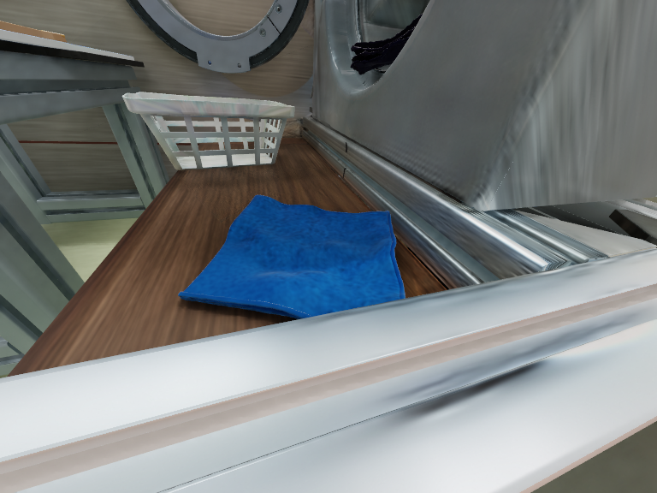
The Euclidean distance from the spot at pixel (267, 46) to the blue cloth at (299, 239) measures thirty-two centimetres.
Along the camera's viewing axis, the spot at pixel (512, 151) is ten centimetres out.
In this image, the depth of the spot at pixel (267, 46) is roughly thirty centimetres.
For the blue cloth at (299, 239) versus the white basket at (152, 102), the deeper object is the white basket.
Comparing how far the spot at pixel (379, 123) and the spot at pixel (257, 172) are from the camera, the nearer is the spot at pixel (379, 123).
Taking depth into account, the white basket at (152, 102) and the spot at pixel (379, 123) are nineteen centimetres apart.
The spot at pixel (62, 335) sits nine centimetres from the camera.
